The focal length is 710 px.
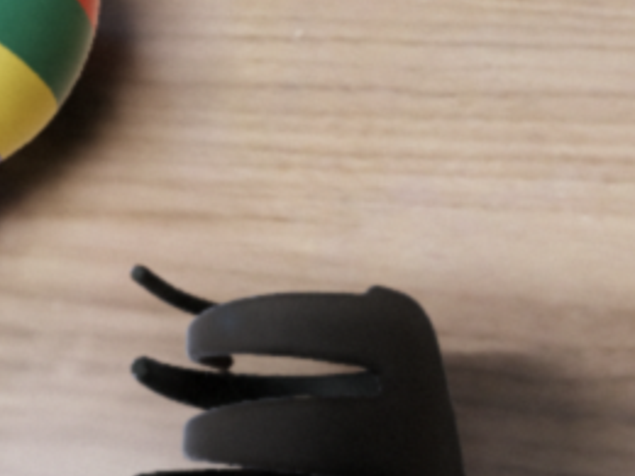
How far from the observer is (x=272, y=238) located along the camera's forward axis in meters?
0.152

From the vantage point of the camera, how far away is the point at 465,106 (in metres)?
0.160

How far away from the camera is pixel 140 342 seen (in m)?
0.146

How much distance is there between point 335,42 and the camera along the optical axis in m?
0.170

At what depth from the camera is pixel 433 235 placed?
0.148 meters

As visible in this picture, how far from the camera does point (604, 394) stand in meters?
0.131

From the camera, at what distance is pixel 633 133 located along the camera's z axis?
15.2cm
